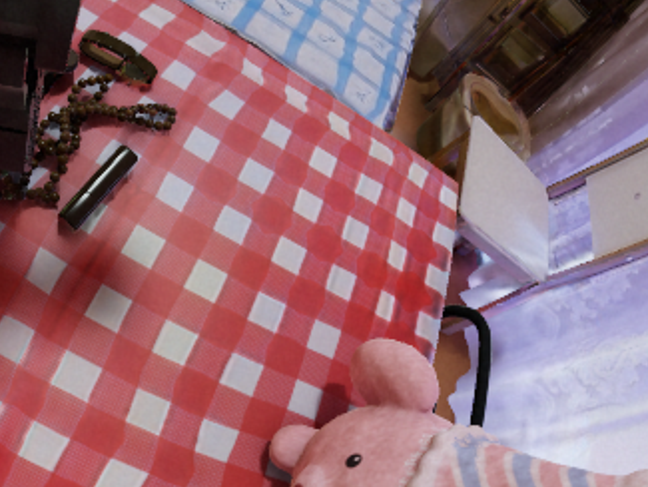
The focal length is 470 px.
Seen from the camera, the dark brown looped band at (142, 68) lies at a depth of 33.7 cm.
In the real scene, the brown bead necklace at (64, 150) and the white chair at (491, 220) are separated by 101.6 cm, point to point.
From the viewpoint of this photo, the brown bead necklace at (64, 150) is 26.8 cm away.
Given the white chair at (491, 220) and the spot at pixel (445, 116), the farther one from the lens is the spot at pixel (445, 116).
Relative to the camera, the spot at pixel (599, 202) sits at a depth of 117.0 cm.
